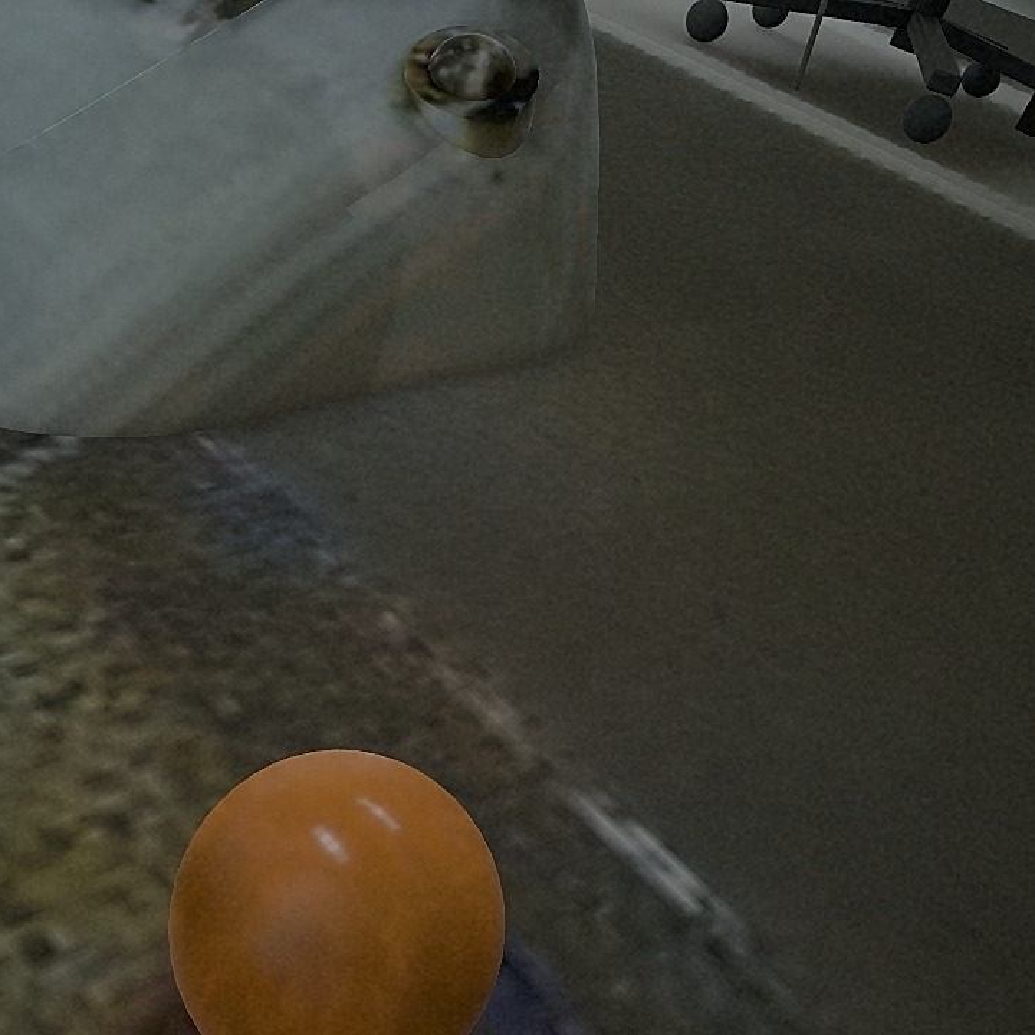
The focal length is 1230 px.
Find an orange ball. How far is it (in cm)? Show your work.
Location: (293, 868)
Endpoints: (172, 892), (501, 892)
Apparent size = 501 − 172 = 329 px
True size ≈ 7.3 cm
Distance from the camera = focal length × true size / apparent size = 1230 × 7.3 / 329 = 27.3 cm
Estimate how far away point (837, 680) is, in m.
0.497
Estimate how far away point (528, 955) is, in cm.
34.4
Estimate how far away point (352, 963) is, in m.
0.252
